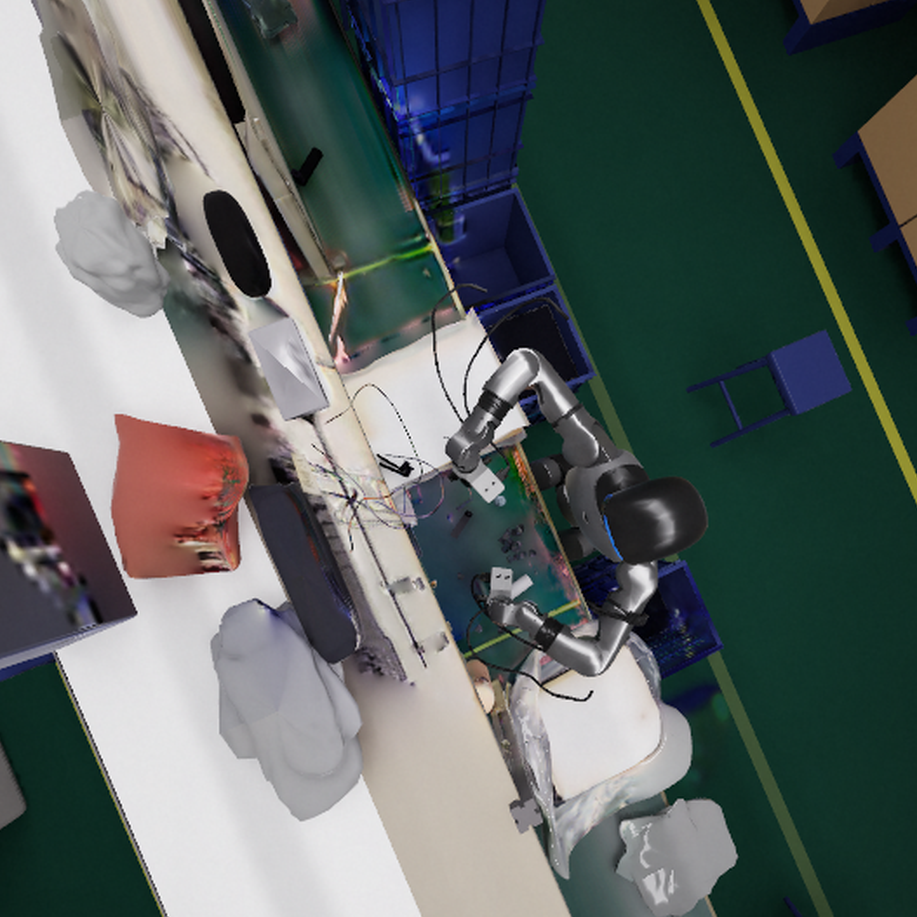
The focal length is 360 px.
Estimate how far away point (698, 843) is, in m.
0.965
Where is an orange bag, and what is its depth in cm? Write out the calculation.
Position in the image: (181, 505)
Edges: (176, 575), (181, 428)
Size in pixels = √((181 - 176)² + (575 - 428)²) = 147 px
Actual size ≈ 18.7 cm
Distance from the camera = focal length × actual size / size in pixels = 360 × 18.7 / 147 = 45.8 cm
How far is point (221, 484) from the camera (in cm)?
46.7
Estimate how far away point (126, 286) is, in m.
0.472
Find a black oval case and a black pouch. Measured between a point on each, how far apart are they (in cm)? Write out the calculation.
Black oval case: pixel (235, 230), depth ≈ 52.7 cm
Black pouch: pixel (310, 592), depth ≈ 48.0 cm
Difference across the image ≈ 52.8 cm
Depth difference = 52.7 - 48.0 = 4.7 cm
Distance = √(difference across the image² + depth difference²) = √(52.8² + 4.7²) = 53.0 cm
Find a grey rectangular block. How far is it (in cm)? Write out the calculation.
Position in the image: (301, 388)
Edges: (269, 323), (307, 415)
Size in pixels = √((307 - 269)² + (415 - 323)²) = 100 px
Actual size ≈ 14.7 cm
Distance from the camera = focal length × actual size / size in pixels = 360 × 14.7 / 100 = 52.9 cm
